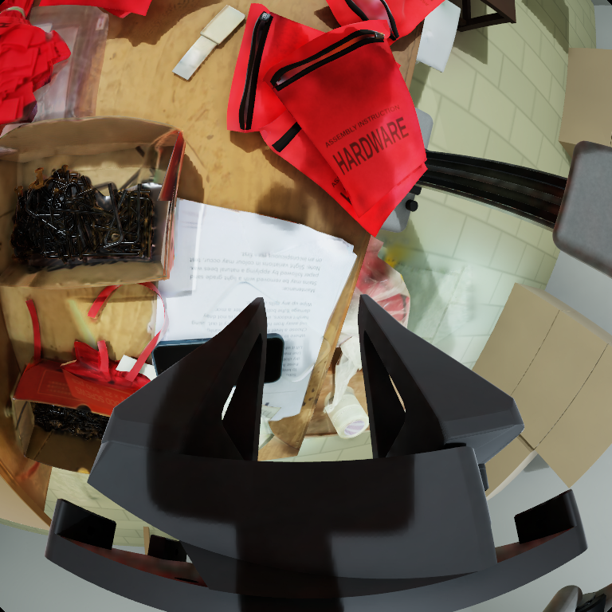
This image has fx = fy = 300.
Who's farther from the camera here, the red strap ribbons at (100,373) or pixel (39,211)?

the red strap ribbons at (100,373)

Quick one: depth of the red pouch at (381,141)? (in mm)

267 millimetres

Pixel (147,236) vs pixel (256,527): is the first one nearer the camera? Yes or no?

no

